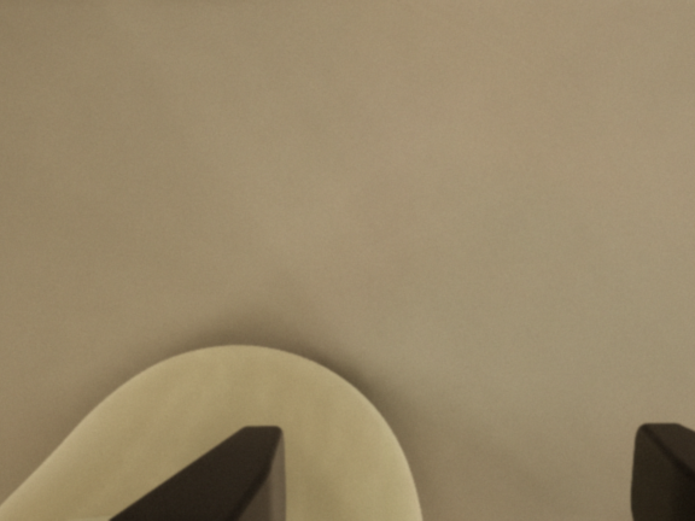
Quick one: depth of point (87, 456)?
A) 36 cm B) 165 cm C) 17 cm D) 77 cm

C

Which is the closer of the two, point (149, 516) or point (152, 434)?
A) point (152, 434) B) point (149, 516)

B

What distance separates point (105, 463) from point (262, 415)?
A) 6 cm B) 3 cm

B

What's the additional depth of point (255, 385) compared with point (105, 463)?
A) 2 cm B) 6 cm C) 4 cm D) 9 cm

C

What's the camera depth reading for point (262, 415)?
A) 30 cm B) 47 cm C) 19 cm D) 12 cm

C

